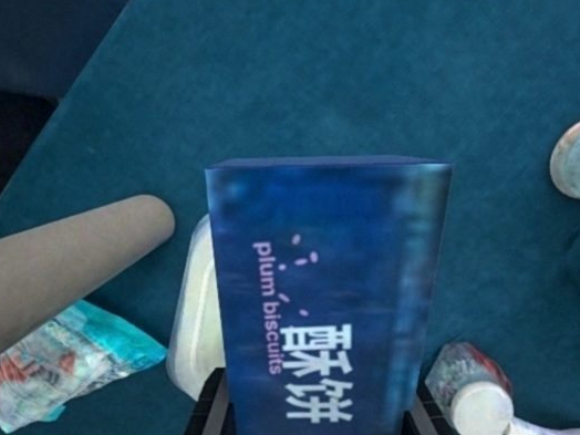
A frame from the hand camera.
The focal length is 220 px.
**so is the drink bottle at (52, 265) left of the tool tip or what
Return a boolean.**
True

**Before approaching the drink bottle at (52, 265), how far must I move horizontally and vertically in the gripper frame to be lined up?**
Move 13.9 cm left and 2.7 cm up.

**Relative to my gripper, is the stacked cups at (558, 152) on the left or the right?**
My answer: right.

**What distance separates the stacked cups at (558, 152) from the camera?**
Its depth is about 19.2 cm.

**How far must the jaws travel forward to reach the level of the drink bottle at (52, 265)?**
It's 3.6 cm.

